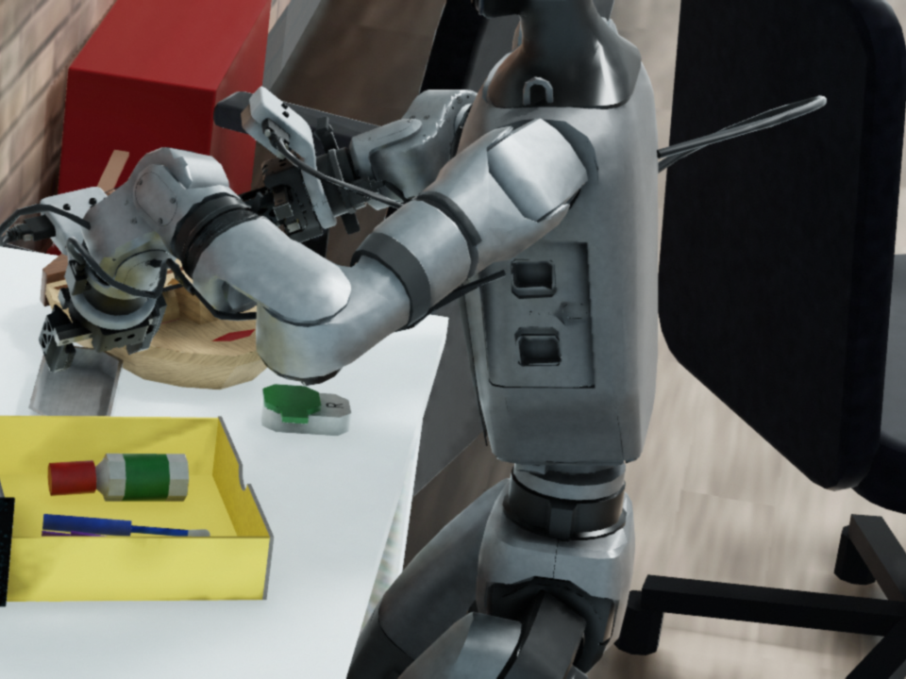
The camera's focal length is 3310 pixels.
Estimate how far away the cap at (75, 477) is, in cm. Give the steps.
True size ≈ 3.4 cm
Opposite edges: (48, 479), (96, 476)
Size in pixels = √((96 − 48)² + (479 − 476)²) = 48 px
Distance = focal length × true size / size in pixels = 3310 × 3.4 / 48 = 234.5 cm
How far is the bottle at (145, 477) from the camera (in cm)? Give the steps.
True size ≈ 6.6 cm
Opposite edges: (96, 477), (188, 477)
Size in pixels = 188 − 96 = 92 px
Distance = focal length × true size / size in pixels = 3310 × 6.6 / 92 = 237.5 cm
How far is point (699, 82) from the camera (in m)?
3.589
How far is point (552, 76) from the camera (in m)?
2.343
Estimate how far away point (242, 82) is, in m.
4.118
